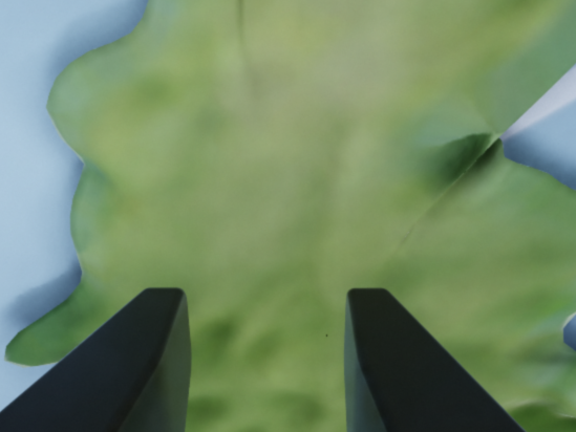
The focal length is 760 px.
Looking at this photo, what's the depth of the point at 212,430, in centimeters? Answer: ~13.4 cm
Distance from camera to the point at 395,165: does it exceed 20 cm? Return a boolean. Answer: false
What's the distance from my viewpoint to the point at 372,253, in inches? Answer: ~4.5 in
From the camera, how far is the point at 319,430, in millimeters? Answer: ~134 mm
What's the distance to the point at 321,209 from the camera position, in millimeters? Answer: ~112 mm
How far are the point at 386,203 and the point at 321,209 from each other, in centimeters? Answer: ~1.0 cm
